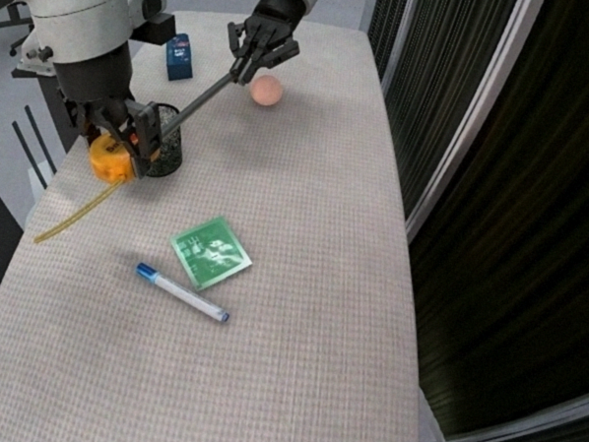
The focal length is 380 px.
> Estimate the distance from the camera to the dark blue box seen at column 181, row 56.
The estimated depth of the dark blue box seen at column 181, row 56 from the camera is 74.9 centimetres.
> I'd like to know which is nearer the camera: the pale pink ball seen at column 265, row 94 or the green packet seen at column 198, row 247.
Out of the pale pink ball seen at column 265, row 94 and the green packet seen at column 198, row 247, closest to the camera is the green packet.
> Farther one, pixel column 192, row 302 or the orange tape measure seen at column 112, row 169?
Of pixel column 192, row 302 and the orange tape measure seen at column 112, row 169, the camera is farther from pixel column 192, row 302.
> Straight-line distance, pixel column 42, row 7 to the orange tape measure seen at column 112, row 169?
Measured point to point, pixel column 42, row 7 and the orange tape measure seen at column 112, row 169 are 19.5 centimetres apart.
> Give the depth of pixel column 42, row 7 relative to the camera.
The camera sees pixel column 42, row 7 at a depth of 21.6 centimetres.
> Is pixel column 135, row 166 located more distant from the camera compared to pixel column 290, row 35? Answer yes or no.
no
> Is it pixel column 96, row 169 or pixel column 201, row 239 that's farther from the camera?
In terms of distance to the camera, between pixel column 96, row 169 and pixel column 201, row 239 the larger belongs to pixel column 201, row 239.
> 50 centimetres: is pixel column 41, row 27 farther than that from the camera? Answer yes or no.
no
